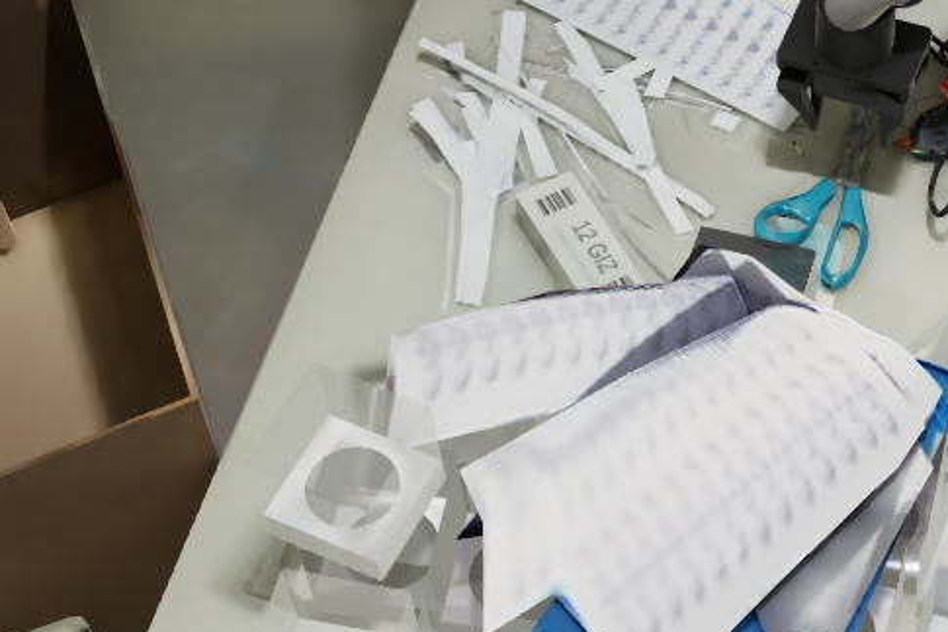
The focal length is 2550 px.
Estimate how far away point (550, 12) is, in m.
2.106
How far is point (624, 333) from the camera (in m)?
1.821
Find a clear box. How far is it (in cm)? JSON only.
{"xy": [329, 462], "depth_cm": 166.7}
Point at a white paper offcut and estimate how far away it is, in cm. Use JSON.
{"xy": [632, 116], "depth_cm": 204.9}
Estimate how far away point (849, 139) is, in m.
2.033
